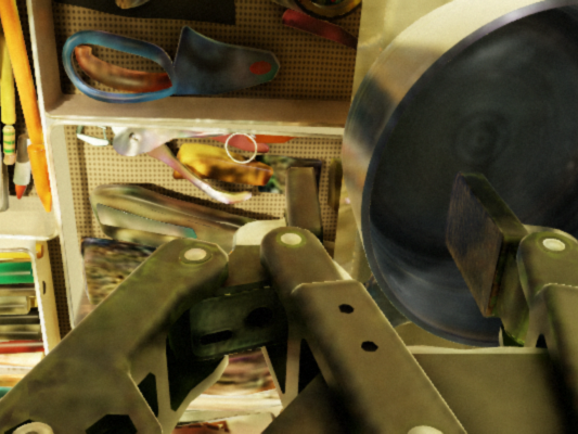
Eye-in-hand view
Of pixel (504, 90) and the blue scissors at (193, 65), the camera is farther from the blue scissors at (193, 65).
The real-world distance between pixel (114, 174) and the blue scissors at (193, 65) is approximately 9.9 centimetres.
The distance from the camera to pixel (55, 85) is 37.6 centimetres.
